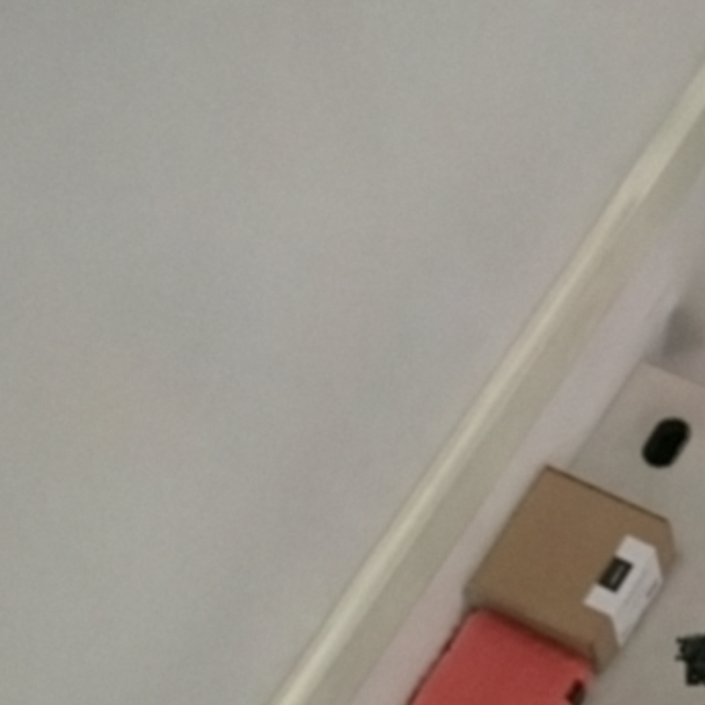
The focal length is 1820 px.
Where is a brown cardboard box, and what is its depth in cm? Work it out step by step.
Pixel: (599, 554)
Endpoints: (504, 525), (645, 606)
Span in pixels = √((645 − 504)² + (606 − 525)²) = 163 px
Physical span ≈ 24.8 cm
Depth = focal length × physical span / span in pixels = 1820 × 24.8 / 163 = 276.9 cm
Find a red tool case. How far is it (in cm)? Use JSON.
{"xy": [517, 673], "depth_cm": 271.1}
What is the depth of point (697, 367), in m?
3.28
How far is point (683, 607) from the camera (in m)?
2.80
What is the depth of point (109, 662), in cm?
197.5
